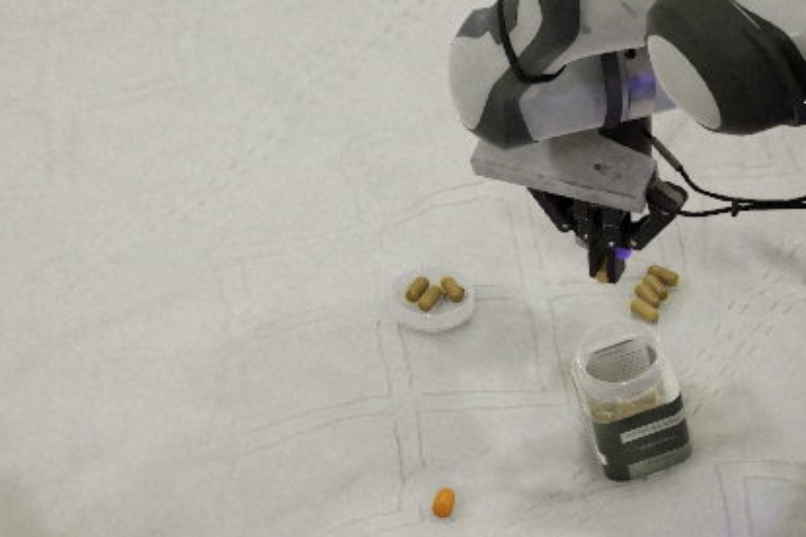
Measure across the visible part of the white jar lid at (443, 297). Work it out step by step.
Actual span ≈ 6.5 cm
Edge pixels: (390, 297), (473, 297)
Span in pixels = 473 - 390 = 83 px
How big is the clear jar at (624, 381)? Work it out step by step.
Actual span ≈ 12.1 cm
Edge pixels: (607, 322), (651, 474)
Span in pixels = √((651 - 607)² + (474 - 322)²) = 158 px
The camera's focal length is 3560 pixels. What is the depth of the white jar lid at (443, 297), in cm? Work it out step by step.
Distance = focal length × actual span / span in pixels = 3560 × 6.5 / 83 = 278.8 cm
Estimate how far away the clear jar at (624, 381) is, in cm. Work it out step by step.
Distance = focal length × actual span / span in pixels = 3560 × 12.1 / 158 = 272.6 cm
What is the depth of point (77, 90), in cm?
304.1
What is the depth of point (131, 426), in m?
2.73
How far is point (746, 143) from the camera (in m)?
2.93
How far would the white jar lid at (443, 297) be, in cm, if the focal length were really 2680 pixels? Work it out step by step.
Distance = focal length × actual span / span in pixels = 2680 × 6.5 / 83 = 209.9 cm
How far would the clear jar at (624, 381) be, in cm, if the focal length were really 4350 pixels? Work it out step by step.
Distance = focal length × actual span / span in pixels = 4350 × 12.1 / 158 = 333.1 cm
